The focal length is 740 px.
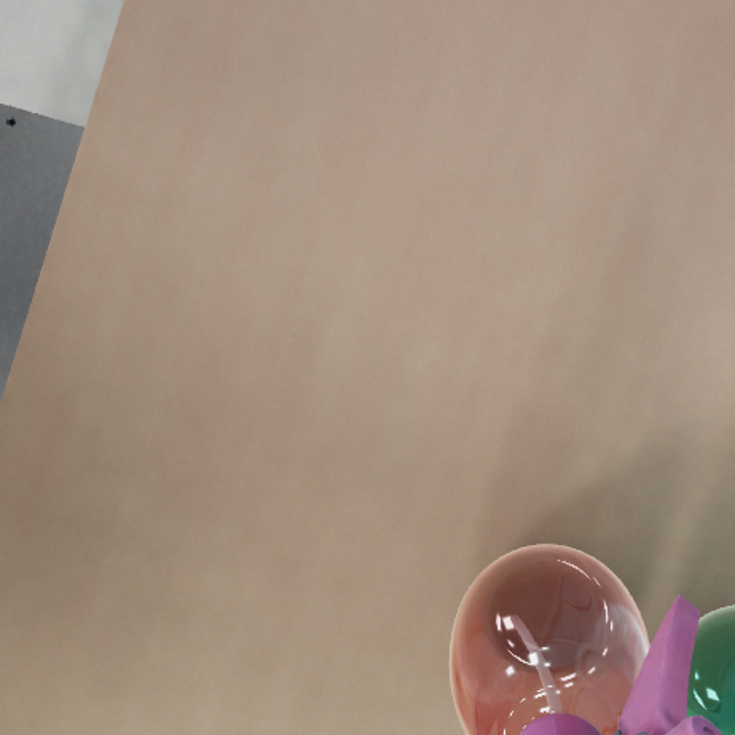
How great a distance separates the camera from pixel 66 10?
123.2cm

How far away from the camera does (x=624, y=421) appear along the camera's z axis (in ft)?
1.106

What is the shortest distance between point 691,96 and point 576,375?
14.2cm

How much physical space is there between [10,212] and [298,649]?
63.4 cm

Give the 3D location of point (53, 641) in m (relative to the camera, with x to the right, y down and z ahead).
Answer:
(-0.148, 0.137, 0.406)

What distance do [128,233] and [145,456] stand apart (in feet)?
0.354

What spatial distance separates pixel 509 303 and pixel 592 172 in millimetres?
73

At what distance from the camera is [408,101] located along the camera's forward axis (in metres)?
0.357

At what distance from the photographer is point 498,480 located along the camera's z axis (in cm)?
35.2

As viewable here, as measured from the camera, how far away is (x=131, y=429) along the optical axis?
0.393 metres

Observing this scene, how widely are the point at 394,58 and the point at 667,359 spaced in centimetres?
19.2

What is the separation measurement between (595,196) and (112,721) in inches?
13.83

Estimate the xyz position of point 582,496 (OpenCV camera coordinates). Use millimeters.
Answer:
(106, 63, 343)

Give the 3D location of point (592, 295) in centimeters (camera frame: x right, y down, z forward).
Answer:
(10.9, -3.4, 33.9)

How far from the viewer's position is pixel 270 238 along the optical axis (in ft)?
1.227

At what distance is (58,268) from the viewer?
398 millimetres

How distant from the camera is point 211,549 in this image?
0.386 m

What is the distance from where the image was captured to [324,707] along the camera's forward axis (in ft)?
1.232
